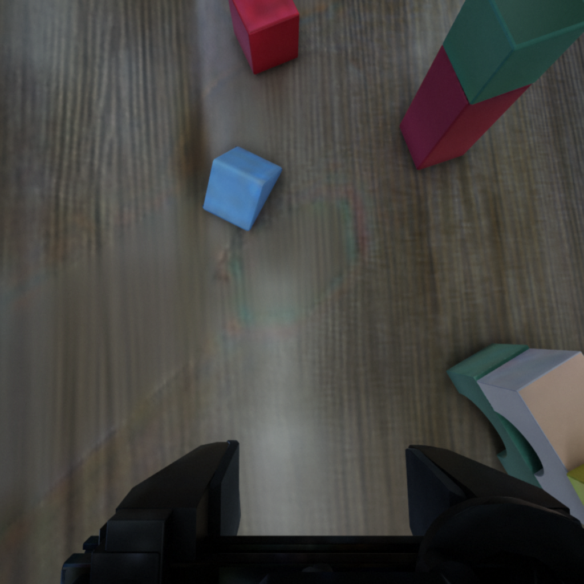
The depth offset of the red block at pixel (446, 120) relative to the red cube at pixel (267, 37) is -2.7 cm.
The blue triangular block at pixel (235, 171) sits 18.6 cm from the camera.
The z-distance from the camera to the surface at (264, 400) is 19.3 cm.
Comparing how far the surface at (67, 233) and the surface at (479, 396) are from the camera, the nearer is the surface at (479, 396).
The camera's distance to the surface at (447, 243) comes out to 20.4 cm.
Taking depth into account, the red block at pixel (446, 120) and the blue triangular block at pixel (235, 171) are 10.2 cm apart.
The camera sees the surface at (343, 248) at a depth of 20.3 cm.
